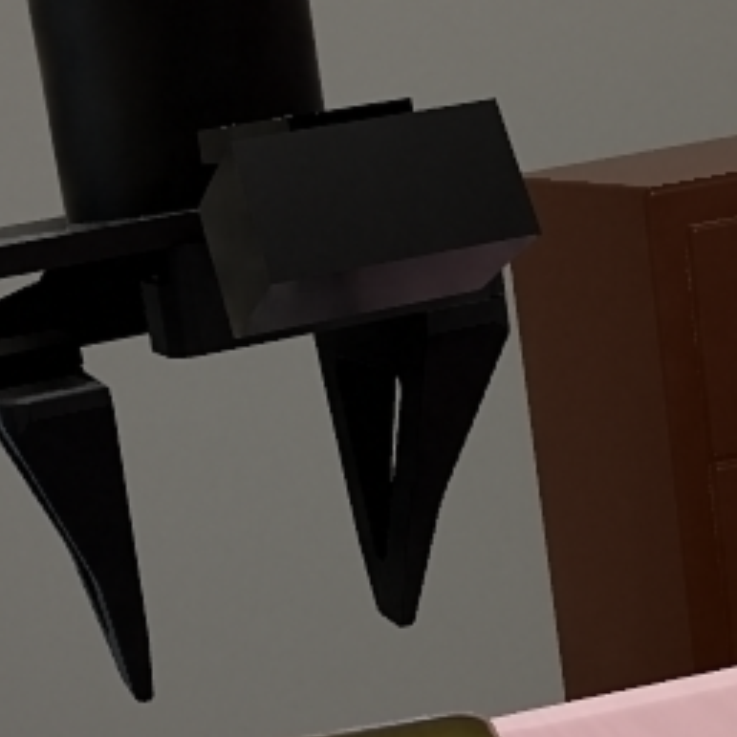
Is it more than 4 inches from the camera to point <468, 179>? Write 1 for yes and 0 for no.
1

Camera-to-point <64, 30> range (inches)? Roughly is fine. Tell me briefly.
Along the camera's viewing axis, point <64, 30> is 11 inches out.

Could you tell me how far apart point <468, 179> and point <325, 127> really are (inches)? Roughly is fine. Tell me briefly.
Between point <468, 179> and point <325, 127>, the distance is 1 inch.

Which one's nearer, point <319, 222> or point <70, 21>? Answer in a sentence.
Checking point <319, 222> against point <70, 21>, the one with less depth is point <319, 222>.

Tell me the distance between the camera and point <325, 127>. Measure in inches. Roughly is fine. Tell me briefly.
By my estimate, point <325, 127> is 8 inches from the camera.

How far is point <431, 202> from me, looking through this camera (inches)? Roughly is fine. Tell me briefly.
The camera's distance to point <431, 202> comes out to 8 inches.

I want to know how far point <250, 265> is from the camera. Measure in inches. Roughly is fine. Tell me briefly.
In camera coordinates, point <250, 265> has a depth of 8 inches.

